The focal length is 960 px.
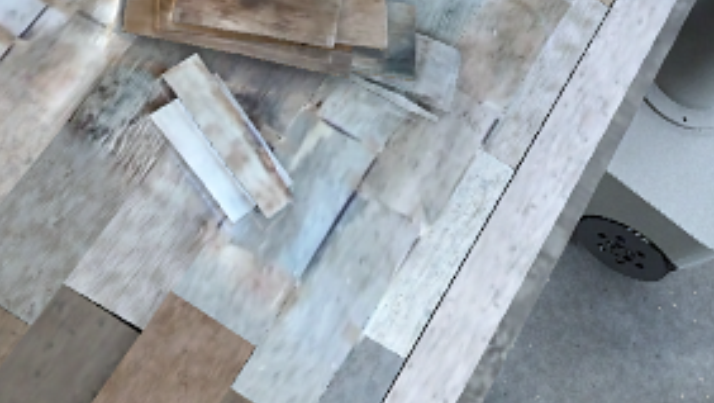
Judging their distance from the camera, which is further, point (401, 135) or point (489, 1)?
point (489, 1)

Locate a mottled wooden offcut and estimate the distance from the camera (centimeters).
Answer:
(198, 79), 103.9 centimeters

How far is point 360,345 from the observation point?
100.7 cm

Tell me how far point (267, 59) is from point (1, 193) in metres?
0.309

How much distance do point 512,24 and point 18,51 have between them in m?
0.561

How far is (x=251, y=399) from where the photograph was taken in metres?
0.971

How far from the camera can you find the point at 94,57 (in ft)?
3.365

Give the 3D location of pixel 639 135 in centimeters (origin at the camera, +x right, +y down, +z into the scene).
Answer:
(48.7, -11.4, 164.2)

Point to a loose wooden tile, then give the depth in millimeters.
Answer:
(353,16), 1081 millimeters

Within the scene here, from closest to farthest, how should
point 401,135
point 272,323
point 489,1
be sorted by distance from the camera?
point 272,323 < point 401,135 < point 489,1

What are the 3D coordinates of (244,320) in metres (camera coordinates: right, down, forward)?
(-0.115, 0.121, 0.990)

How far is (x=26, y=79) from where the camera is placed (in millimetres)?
1004

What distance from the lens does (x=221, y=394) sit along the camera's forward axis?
0.965 meters

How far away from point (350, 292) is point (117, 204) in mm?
258

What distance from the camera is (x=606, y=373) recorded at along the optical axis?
6.098 ft

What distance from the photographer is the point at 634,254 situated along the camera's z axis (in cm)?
180.6

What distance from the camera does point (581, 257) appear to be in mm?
1906

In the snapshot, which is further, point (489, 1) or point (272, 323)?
point (489, 1)

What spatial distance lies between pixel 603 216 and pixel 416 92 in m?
0.775
